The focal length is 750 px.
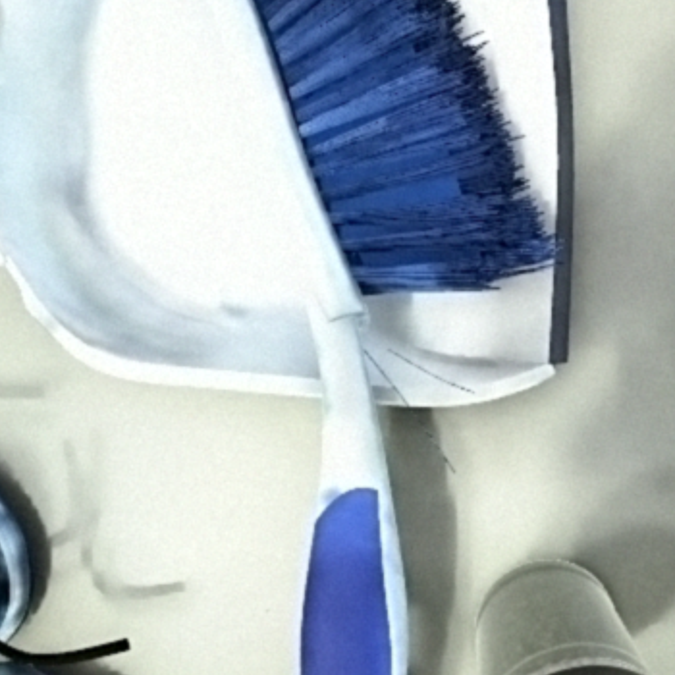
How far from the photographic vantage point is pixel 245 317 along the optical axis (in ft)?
0.80

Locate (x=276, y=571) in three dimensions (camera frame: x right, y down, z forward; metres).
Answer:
(-0.021, 0.081, 0.250)

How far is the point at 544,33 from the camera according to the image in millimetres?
225

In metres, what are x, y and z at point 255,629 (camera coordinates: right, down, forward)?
(-0.029, 0.104, 0.251)

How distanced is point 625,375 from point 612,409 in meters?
0.01

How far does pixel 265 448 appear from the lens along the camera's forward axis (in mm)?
251

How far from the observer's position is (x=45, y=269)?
220mm

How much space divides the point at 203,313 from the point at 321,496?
8.5 cm

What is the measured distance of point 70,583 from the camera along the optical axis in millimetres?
262

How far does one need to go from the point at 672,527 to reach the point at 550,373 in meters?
0.07

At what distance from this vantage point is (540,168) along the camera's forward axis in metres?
0.22

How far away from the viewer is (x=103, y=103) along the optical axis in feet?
0.85

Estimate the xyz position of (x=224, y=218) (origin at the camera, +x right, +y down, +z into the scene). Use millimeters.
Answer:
(-38, -41, 250)

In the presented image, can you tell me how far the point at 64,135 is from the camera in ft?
0.82

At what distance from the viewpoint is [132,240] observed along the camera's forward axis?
0.26 m

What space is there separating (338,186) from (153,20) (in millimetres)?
116
